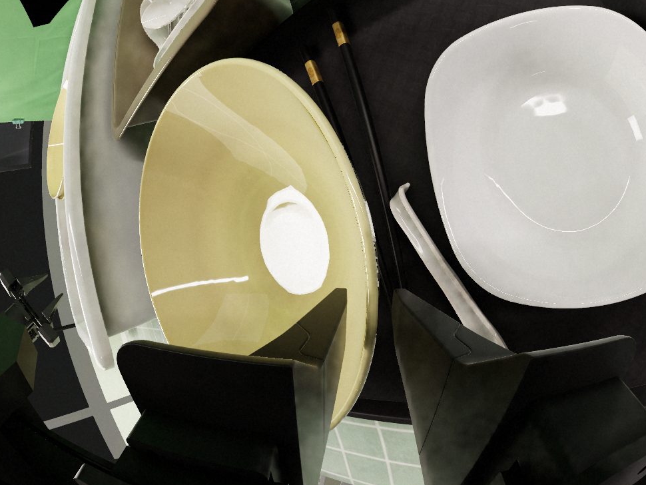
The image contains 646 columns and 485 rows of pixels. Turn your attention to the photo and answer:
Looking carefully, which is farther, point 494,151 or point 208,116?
point 208,116

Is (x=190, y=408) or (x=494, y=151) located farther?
(x=494, y=151)

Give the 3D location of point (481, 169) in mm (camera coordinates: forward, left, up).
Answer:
(130, -76, 35)

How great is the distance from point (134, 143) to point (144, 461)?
34.1 cm

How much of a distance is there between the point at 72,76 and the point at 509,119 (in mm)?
374

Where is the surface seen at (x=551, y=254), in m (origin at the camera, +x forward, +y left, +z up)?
(0.112, -0.103, -0.006)

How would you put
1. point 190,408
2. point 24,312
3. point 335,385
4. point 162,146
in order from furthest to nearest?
point 24,312, point 162,146, point 335,385, point 190,408

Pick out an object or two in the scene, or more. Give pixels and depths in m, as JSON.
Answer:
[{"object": "white square bowl", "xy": [541, 110], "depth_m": 0.110}, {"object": "black chopstick", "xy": [368, 130], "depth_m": 0.170}, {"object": "white spoon", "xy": [460, 292], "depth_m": 0.147}]

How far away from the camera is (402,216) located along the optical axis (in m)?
0.160

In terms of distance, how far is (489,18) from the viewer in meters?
0.117

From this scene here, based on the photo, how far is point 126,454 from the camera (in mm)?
36

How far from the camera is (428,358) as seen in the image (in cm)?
6.8

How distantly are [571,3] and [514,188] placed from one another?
0.111 meters

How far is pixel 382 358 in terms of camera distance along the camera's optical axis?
0.635ft

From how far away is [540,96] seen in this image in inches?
4.27

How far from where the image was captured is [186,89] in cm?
15.7

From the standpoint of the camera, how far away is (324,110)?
187 millimetres

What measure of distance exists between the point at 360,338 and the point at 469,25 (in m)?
0.171
